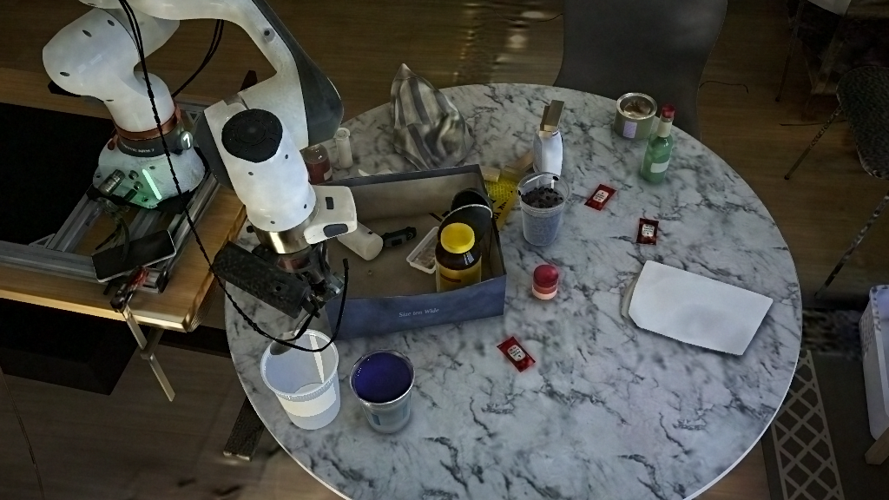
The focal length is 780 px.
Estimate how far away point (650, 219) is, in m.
1.516
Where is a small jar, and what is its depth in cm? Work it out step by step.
Position in the image: (547, 280)
Opposite edges: (545, 264), (545, 301)
Apparent size = 301 - 264 = 37 px
Physical size ~ 6.6 cm
Distance = focal length * physical size / apparent size = 780 * 6.6 / 37 = 139.1 cm
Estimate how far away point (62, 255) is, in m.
1.490
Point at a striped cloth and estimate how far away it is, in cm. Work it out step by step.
Position in the image: (442, 145)
Opposite edges: (400, 154), (445, 94)
Apparent size = sqrt((445 - 400)**2 + (154 - 94)**2) = 75 px
Physical size ~ 16.2 cm
Distance = focal length * physical size / apparent size = 780 * 16.2 / 75 = 168.5 cm
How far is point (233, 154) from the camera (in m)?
0.864
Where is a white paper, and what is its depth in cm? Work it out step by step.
Position in the image: (731, 320)
Opposite edges: (626, 288), (756, 329)
Apparent size = sqrt((756 - 626)**2 + (329 - 288)**2) = 136 px
Physical size ~ 22.7 cm
Distance = focal length * physical size / apparent size = 780 * 22.7 / 136 = 130.2 cm
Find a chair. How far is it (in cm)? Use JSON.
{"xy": [859, 94], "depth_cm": 217.1}
